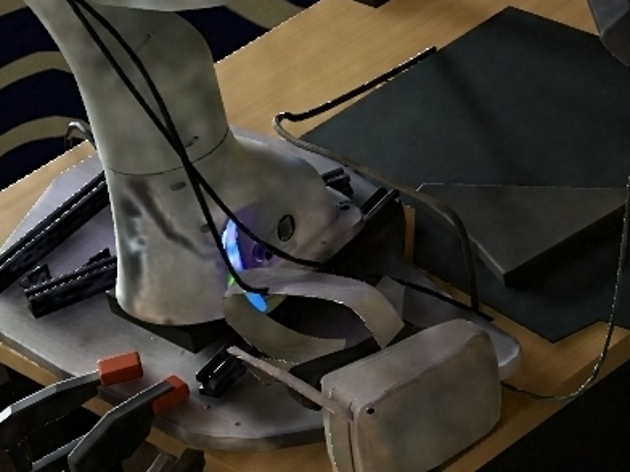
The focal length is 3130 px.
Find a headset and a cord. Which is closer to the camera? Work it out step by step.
Headset: pixel (389, 384), depth ≈ 241.0 cm
Cord: pixel (323, 108), depth ≈ 280.4 cm
Depths: 241.0 < 280.4
Closer to the camera: headset
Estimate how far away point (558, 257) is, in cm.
265.8
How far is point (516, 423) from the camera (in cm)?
249.0
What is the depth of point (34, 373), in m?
2.70
